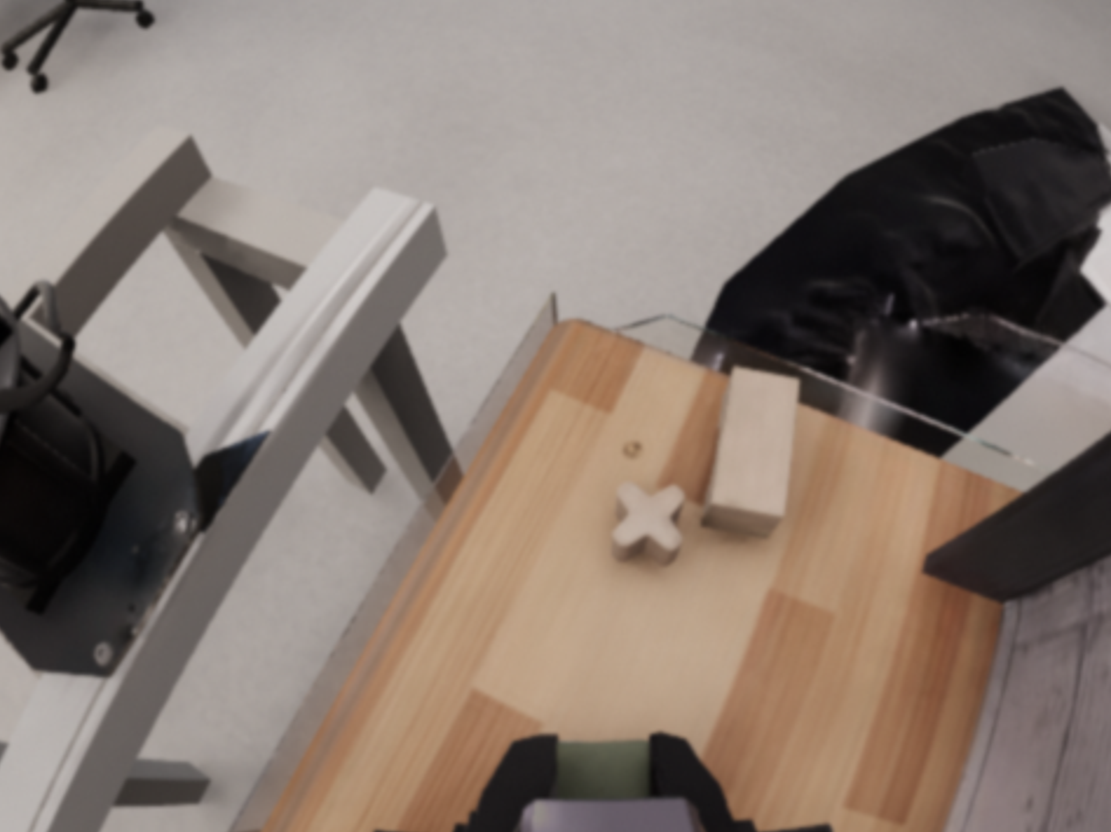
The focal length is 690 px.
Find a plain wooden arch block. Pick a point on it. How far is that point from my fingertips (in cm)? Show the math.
Where the fingertips would meet: pixel (597, 774), depth ≈ 15.7 cm
Plain wooden arch block: pixel (730, 505), depth ≈ 24.4 cm
Ahead = object depth − fingertip depth = 24.4 − 15.7 = 8.7 cm
Right of the fingertips ≈ 5.0 cm
Down from the fingertips ≈ -5.5 cm
Distance = √(ahead² + right² + down²) = √(8.7² + 5.0² + (-5.5)²) = 11.4 cm
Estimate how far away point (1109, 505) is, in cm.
15.8
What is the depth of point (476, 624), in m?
0.25
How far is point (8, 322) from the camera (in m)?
0.19
